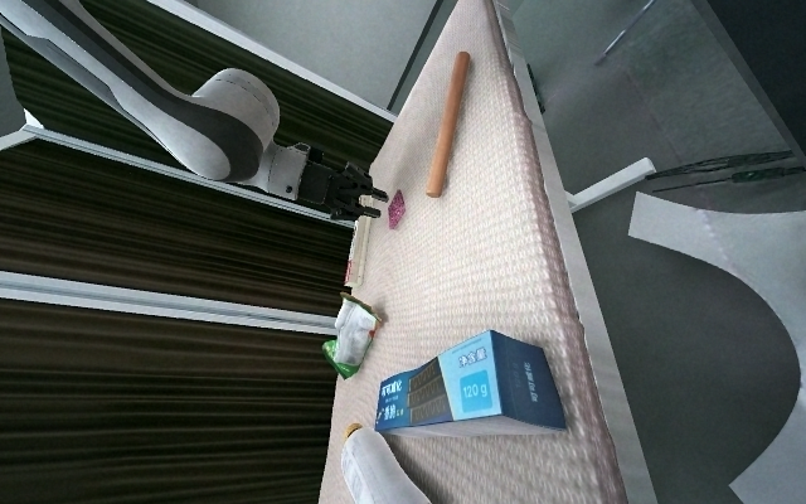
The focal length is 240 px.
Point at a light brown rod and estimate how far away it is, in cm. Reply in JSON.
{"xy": [464, 62], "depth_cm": 37.8}
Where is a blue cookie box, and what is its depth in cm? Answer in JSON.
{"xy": [416, 403], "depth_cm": 21.5}
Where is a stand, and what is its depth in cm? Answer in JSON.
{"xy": [612, 44], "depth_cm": 89.5}
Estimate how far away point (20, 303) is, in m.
0.51
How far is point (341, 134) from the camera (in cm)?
92.7
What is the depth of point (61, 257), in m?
0.57
